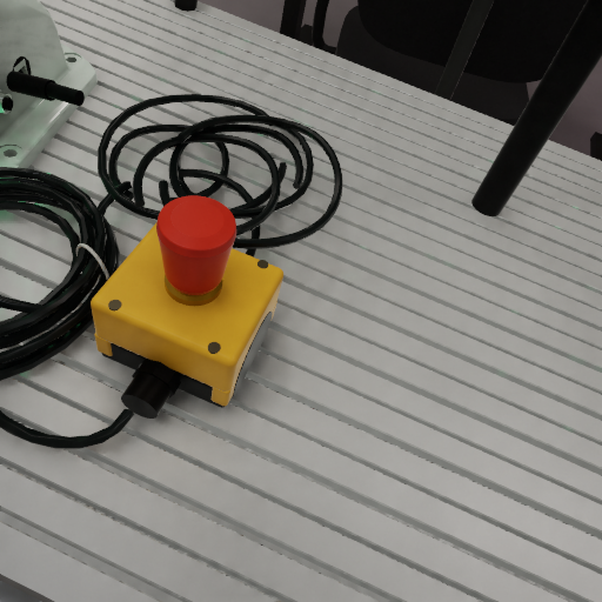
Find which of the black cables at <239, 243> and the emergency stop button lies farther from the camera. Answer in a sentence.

My answer is the black cables.

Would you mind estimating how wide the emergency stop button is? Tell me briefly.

roughly 9 centimetres

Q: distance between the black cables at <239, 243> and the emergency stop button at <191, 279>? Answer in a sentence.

The distance is about 7 centimetres.

